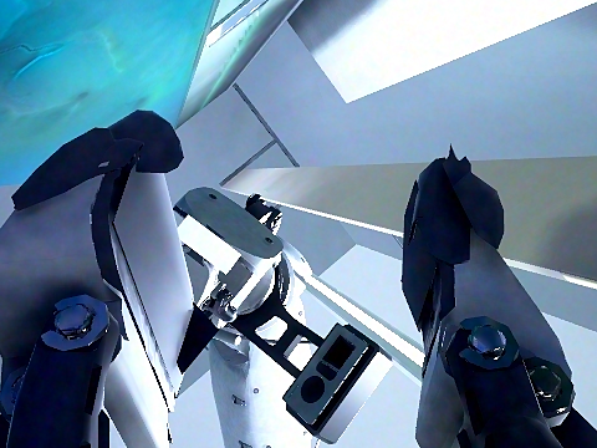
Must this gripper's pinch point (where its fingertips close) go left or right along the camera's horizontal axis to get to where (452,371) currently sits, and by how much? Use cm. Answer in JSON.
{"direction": "right", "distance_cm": 2.2}

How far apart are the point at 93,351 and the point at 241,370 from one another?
0.44m

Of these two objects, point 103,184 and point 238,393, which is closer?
point 103,184

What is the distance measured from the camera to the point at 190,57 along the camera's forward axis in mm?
1218

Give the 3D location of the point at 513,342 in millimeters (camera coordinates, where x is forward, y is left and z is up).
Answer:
(81, -30, -17)

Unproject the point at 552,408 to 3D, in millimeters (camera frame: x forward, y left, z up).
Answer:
(82, -36, -26)

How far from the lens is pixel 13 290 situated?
0.08 meters

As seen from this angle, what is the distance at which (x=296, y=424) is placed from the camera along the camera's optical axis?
520 mm

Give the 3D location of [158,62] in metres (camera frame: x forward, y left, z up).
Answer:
(0.992, 0.245, 0.282)

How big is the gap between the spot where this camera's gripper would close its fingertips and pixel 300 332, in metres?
0.29

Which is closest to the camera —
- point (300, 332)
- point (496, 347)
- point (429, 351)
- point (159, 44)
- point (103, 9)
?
point (496, 347)

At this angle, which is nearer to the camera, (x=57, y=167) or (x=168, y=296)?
(x=57, y=167)

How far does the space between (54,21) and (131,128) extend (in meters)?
0.44

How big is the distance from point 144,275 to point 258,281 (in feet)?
0.97

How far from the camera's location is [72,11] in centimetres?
47.9

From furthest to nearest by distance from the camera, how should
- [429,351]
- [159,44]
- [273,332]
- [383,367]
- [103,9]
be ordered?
1. [159,44]
2. [103,9]
3. [273,332]
4. [383,367]
5. [429,351]

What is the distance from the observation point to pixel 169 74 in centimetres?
121.0

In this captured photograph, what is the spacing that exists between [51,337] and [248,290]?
0.30 m

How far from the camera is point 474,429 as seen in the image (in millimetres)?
73

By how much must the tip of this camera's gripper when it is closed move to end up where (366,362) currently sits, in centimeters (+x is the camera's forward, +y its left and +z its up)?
(21.8, -4.2, -9.3)

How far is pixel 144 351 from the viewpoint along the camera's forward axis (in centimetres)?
9.7

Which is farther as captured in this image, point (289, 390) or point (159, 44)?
point (159, 44)

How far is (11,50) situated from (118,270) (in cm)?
45.2

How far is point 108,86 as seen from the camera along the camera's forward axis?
34.19 inches

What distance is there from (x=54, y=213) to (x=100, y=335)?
2.0cm

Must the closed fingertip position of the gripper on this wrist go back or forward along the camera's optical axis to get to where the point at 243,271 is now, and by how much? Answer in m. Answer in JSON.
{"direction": "forward", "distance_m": 0.225}

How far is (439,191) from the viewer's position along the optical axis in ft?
0.37
